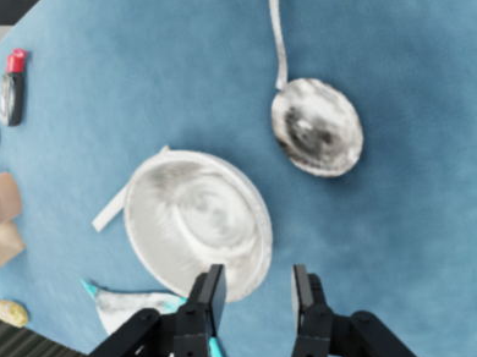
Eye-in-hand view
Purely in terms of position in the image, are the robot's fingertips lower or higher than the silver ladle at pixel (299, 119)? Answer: Lower.
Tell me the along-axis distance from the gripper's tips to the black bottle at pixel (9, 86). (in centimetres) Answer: About 16.7cm.
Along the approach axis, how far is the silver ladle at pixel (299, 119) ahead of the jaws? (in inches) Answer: About 3.8in.
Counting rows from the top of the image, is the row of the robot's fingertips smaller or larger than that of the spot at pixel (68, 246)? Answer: Larger.
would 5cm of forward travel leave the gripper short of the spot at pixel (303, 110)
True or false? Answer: True.
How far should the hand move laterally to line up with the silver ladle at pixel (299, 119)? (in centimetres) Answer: Right by 2.8cm.
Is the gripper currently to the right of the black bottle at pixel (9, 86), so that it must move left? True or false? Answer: True.
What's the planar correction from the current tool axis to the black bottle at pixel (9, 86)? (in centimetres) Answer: Left by 33.8cm; up by 14.6cm.
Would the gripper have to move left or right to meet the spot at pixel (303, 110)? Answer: Right.
